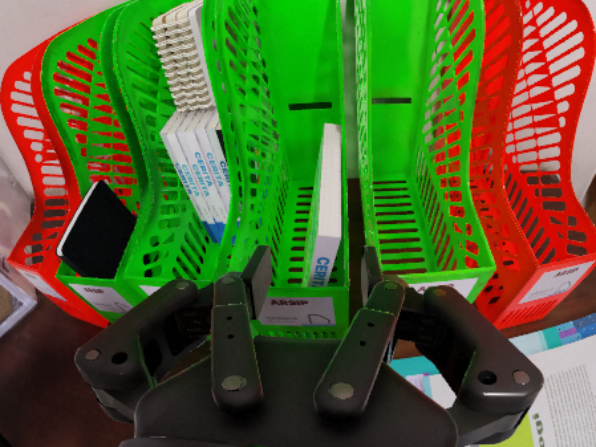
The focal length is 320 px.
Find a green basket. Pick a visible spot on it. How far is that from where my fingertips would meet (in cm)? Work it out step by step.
Where the fingertips would meet: pixel (316, 260), depth ≈ 16.6 cm
Green basket: pixel (303, 65), depth ≈ 32.2 cm
Forward = object depth − fingertip depth = 32.2 − 16.6 = 15.6 cm
Right of the fingertips ≈ -2.8 cm
Down from the fingertips ≈ -18.5 cm
Distance = √(forward² + right² + down²) = √(15.6² + (-2.8)² + (-18.5)²) = 24.4 cm
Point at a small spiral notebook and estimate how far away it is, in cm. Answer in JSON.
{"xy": [162, 40], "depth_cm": 21.5}
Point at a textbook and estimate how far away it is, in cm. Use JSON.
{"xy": [536, 341], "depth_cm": 26.4}
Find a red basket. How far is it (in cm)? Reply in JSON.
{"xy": [546, 284], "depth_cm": 21.7}
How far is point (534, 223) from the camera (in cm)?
37.9
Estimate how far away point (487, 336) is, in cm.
8.6
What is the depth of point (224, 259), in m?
0.223
